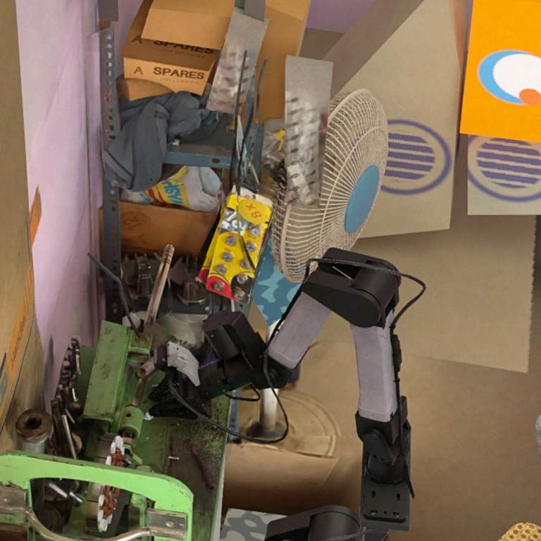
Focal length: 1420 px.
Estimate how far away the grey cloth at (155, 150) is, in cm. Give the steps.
Real size ≈ 19.7 cm
Edge pixels: (151, 188), (162, 85)
Size in the image = √((162 - 151)² + (188 - 85)²) = 104 px
Distance = focal length × real size / size in the image = 1420 × 19.7 / 104 = 269.0 cm
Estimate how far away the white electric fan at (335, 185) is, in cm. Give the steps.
Real size ≈ 42.1 cm
Edge pixels: (287, 278), (379, 101)
Size in the image = √((379 - 287)² + (278 - 101)²) = 199 px
Distance = focal length × real size / size in the image = 1420 × 42.1 / 199 = 300.4 cm
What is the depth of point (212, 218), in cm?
283.0
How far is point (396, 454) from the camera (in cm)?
226.5
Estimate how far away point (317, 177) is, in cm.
260.8
